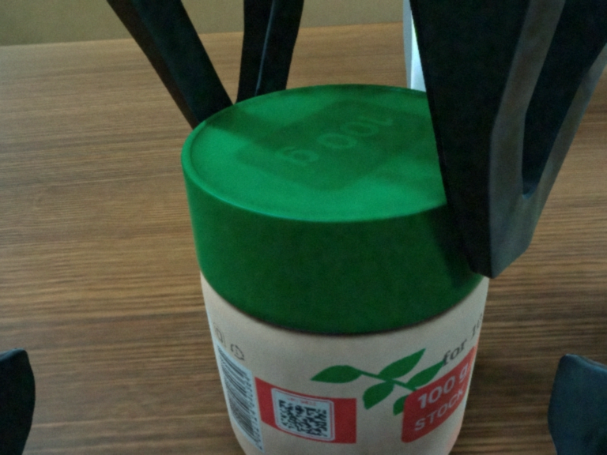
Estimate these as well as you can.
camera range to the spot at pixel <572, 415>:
9.5 cm.
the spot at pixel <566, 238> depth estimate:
23.0 cm.
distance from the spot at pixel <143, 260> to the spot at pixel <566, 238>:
17.2 cm.
